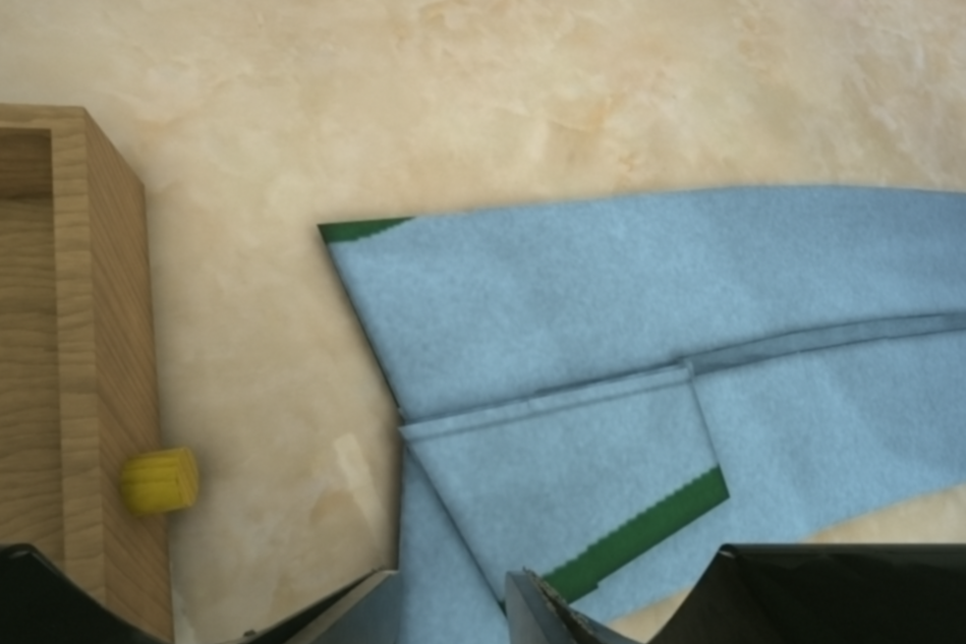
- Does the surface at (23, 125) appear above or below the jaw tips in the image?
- In the image, the surface at (23, 125) is above the jaw tips.
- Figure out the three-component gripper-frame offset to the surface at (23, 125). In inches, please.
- Roughly 4.8 inches to the left, 4.3 inches up and 2.2 inches forward.
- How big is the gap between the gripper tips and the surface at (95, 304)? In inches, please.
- 4.8 inches in a straight line.
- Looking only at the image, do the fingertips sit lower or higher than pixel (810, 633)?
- In the image, the fingertips appear higher than pixel (810, 633).
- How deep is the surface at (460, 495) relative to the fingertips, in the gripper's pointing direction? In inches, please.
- Still 1.3 inches.
